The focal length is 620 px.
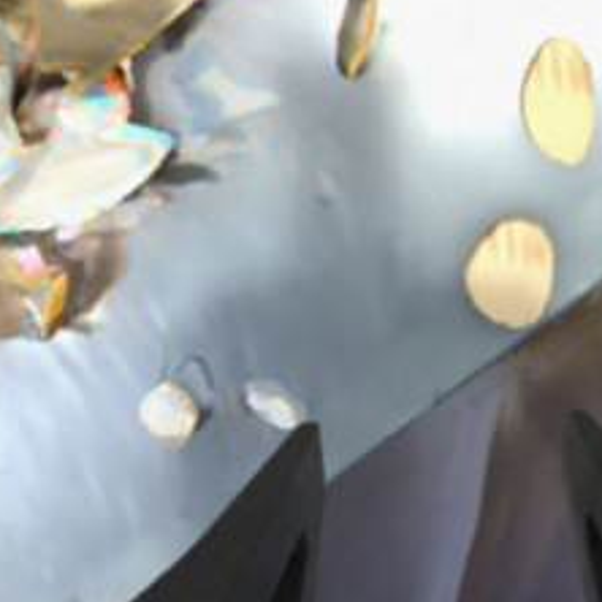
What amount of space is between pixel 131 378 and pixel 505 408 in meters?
0.648

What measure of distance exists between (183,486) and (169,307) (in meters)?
0.057

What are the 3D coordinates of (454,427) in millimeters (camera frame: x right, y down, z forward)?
(212, 161, 870)

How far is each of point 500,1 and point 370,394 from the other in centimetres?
11.5

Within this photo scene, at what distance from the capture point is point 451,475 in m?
0.729

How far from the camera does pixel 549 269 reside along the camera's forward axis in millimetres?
159

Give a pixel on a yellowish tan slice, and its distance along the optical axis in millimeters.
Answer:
(554, 85), 139 millimeters

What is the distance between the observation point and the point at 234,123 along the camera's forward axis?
0.538 feet

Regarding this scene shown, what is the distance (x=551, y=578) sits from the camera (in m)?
0.428

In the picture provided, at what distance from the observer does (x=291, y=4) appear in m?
0.148

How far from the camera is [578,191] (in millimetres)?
152

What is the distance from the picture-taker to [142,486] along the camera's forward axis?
0.217 m

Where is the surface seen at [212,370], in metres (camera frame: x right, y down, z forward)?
(-0.022, 0.016, 0.196)

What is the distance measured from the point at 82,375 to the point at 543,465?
0.479 metres

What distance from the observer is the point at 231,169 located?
170 millimetres
